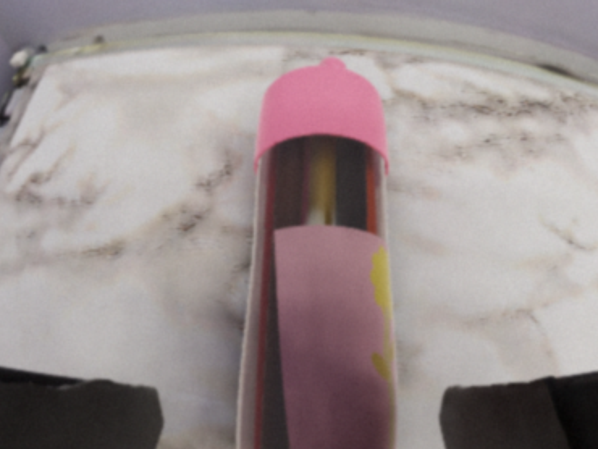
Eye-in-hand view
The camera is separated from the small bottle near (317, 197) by 100 millimetres.
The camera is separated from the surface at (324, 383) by 81 millimetres.
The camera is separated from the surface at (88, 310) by 132 millimetres.
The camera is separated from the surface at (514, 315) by 127 millimetres.
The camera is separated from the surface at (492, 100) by 164 millimetres.
